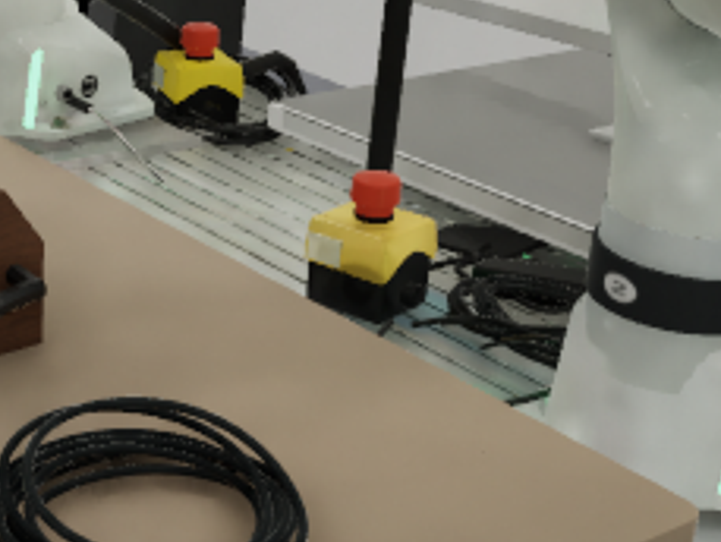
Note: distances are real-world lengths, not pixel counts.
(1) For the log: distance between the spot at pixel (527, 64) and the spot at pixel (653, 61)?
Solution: approximately 89.5 cm
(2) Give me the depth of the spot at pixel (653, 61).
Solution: approximately 98.1 cm
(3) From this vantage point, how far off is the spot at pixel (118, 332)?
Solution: approximately 88.0 cm
